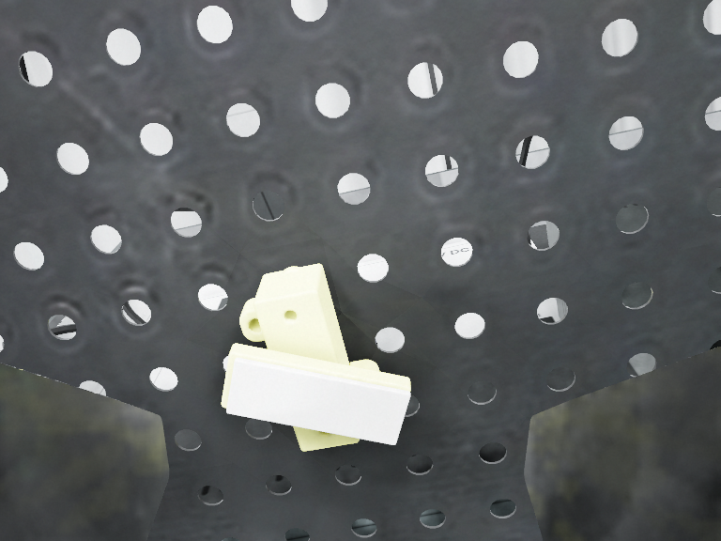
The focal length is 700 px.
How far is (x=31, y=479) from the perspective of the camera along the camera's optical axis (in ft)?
0.21

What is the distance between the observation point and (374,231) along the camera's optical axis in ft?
0.42

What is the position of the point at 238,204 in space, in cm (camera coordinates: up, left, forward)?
(1.2, 2.2, 12.7)

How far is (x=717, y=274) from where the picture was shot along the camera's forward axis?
312mm

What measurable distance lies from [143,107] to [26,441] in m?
0.07

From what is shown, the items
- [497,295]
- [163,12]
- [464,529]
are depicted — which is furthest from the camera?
[464,529]

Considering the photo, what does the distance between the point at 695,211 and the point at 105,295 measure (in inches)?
4.38

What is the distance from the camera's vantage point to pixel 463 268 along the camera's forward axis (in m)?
0.13

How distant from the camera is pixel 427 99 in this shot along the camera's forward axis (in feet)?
0.39

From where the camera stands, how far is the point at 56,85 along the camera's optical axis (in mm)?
119

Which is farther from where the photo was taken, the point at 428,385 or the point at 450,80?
the point at 428,385

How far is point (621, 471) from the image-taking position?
0.231 ft

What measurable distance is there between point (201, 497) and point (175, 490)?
82 millimetres

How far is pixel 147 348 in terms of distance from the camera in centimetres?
14.1

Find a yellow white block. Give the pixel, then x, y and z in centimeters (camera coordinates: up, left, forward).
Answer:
(354,396), at (-2.2, 0.1, 12.2)

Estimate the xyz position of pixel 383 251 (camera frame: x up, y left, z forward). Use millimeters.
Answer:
(4, -4, 130)

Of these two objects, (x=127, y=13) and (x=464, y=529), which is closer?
(x=127, y=13)

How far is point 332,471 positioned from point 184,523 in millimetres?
38
